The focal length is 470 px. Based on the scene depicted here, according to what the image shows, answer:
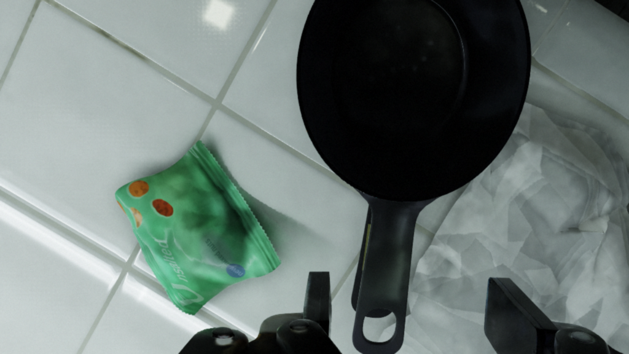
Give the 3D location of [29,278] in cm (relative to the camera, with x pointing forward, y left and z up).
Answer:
(28.0, 17.1, -6.1)

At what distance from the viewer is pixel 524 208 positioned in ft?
0.741

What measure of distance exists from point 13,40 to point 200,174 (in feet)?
0.417

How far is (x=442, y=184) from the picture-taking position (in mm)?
191

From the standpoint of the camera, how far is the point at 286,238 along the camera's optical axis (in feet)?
0.867

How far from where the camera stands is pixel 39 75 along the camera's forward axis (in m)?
0.259

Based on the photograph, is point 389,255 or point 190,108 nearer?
point 389,255

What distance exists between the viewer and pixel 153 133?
260 mm

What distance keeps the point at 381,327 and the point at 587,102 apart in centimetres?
16.4

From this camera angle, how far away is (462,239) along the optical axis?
0.782ft

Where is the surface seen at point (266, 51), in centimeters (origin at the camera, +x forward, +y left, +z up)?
(24.8, 2.6, 6.7)

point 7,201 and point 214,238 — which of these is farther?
point 7,201

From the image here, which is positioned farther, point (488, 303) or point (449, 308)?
point (449, 308)

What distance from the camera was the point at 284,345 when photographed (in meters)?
0.110

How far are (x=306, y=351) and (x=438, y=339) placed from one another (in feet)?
0.523

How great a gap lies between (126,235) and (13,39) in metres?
0.124

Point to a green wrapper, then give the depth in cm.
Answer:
[169, 206], 24.8 cm

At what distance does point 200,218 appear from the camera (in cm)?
24.8
